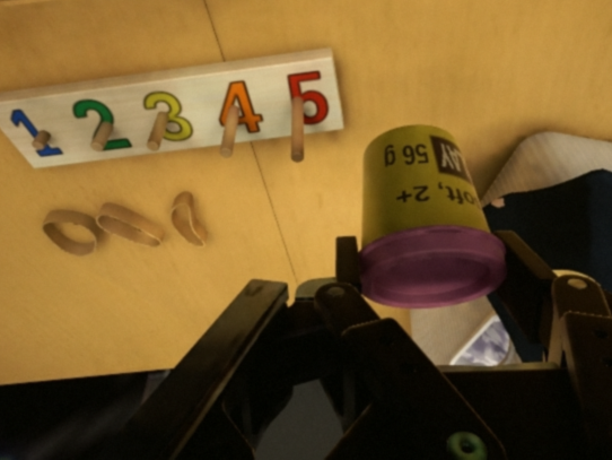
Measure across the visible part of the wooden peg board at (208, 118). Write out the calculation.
True span ≈ 21.4 cm
Edge pixels: (14, 145), (339, 101)
Span in the image = sqrt((339 - 14)^2 + (145 - 101)^2) = 328 px
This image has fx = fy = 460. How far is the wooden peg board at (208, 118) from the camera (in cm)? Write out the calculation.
Depth = focal length * true span / span in the image = 460 * 21.4 / 328 = 30.0 cm
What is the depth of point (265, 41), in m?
0.270
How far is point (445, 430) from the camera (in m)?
0.071
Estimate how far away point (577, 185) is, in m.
0.241
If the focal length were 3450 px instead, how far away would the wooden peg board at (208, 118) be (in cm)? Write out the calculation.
Depth = focal length * true span / span in the image = 3450 * 21.4 / 328 = 225.1 cm
